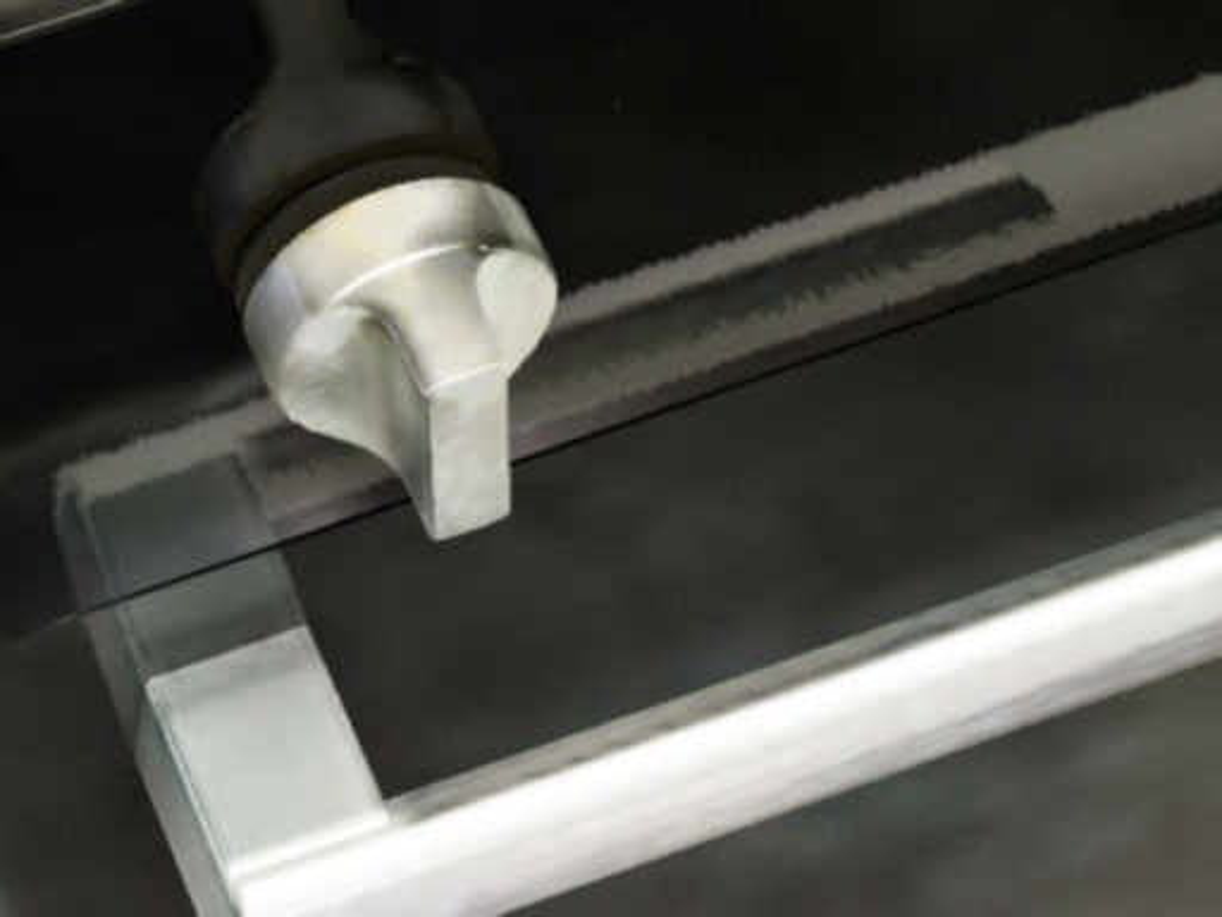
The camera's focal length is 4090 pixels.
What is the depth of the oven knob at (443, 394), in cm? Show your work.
Physical size: about 4.7 cm
Endpoints: (334, 176), (504, 515)
Size in pixels = sqrt((504 - 334)^2 + (515 - 176)^2) = 379 px
Depth = focal length * physical size / size in pixels = 4090 * 4.7 / 379 = 50.7 cm
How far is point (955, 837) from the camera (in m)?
0.74
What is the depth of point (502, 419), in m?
0.49
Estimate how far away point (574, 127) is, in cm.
50.6
